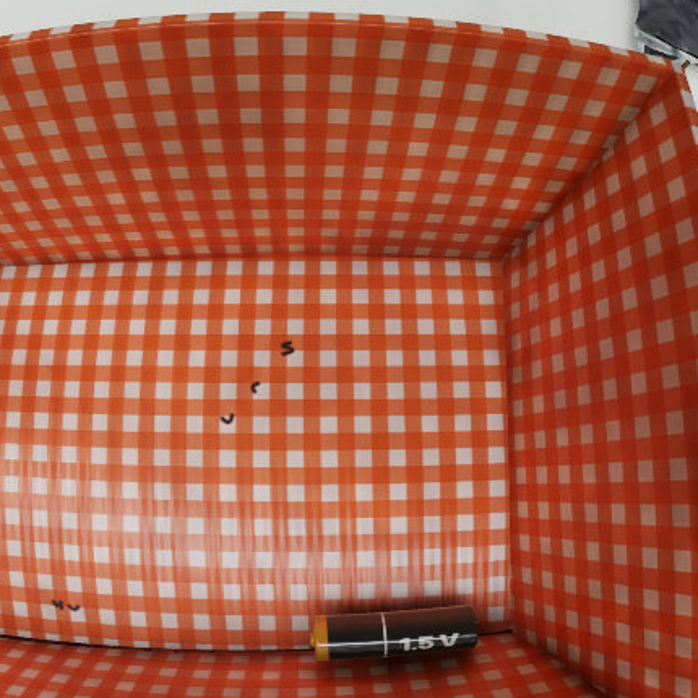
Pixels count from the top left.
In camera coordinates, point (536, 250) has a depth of 6.9 inches.
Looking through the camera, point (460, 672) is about 5.9 inches away.
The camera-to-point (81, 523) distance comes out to 6.6 inches.
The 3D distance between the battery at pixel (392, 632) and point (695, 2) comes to 13.4 inches.
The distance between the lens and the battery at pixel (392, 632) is 6.2 inches.
